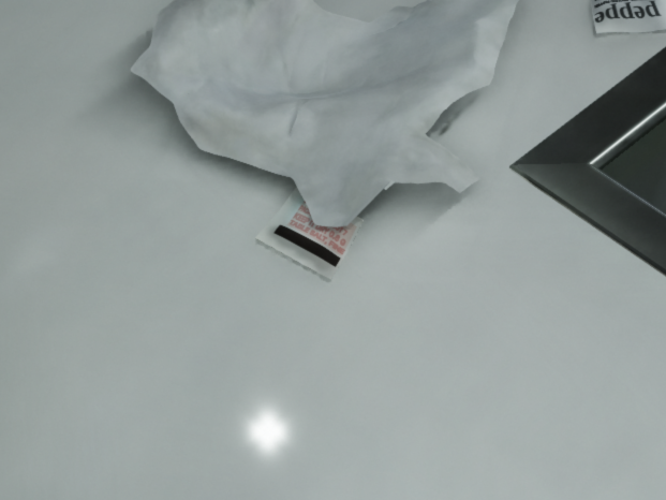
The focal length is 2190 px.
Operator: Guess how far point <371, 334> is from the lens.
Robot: ~24.8 in
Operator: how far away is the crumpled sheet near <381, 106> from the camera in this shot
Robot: ~26.3 in
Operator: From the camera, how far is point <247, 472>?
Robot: ~23.6 in
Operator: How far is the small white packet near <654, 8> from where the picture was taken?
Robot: ~28.0 in
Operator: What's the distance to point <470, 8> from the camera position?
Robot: ~27.6 in
